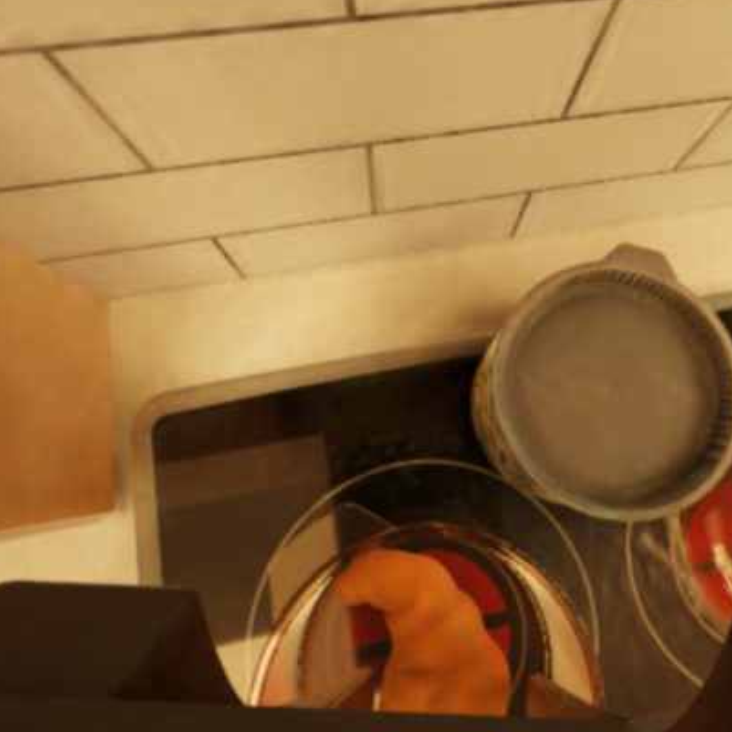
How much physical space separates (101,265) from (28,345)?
3.1 cm

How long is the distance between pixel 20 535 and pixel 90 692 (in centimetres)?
13.1

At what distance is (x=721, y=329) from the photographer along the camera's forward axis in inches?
4.87

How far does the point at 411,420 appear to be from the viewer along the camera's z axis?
18.2 centimetres

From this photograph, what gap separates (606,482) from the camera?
0.423 feet

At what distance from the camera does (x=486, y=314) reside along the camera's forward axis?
0.622 ft

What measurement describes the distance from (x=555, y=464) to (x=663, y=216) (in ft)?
0.41

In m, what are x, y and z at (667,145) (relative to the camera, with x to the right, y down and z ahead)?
(0.091, -0.067, 0.139)

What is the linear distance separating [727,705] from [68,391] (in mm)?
176

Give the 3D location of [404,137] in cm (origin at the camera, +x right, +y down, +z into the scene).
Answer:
(1.1, -5.6, 12.4)

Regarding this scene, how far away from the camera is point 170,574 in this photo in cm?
18.3

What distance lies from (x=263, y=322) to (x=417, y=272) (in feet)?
0.19

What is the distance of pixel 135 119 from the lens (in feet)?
0.36

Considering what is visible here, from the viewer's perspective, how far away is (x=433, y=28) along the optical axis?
9.2cm

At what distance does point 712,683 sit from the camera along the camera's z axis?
0.160ft

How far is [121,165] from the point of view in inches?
4.96

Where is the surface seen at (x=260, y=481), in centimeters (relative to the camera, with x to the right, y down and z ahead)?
(-3.0, 3.5, 18.4)
